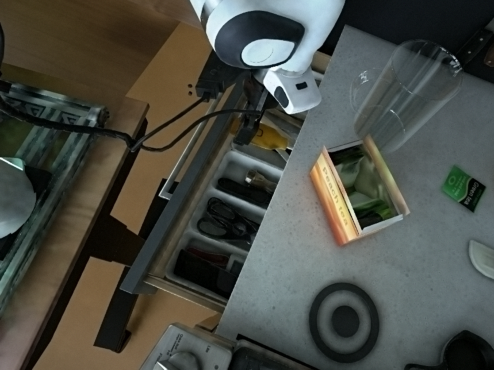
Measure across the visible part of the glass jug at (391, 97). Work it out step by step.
Real size ≈ 21.2 cm
Opposite edges: (354, 133), (445, 48)
Size in the image = √((445 − 354)² + (133 − 48)²) = 125 px
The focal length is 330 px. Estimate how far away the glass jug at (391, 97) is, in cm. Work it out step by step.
Depth = focal length × real size / size in the image = 330 × 21.2 / 125 = 56.0 cm
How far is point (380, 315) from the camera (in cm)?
53.3
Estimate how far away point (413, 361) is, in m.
0.513
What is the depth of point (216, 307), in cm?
56.7
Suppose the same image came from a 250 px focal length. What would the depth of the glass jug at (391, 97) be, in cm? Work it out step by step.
Depth = focal length × real size / size in the image = 250 × 21.2 / 125 = 42.4 cm
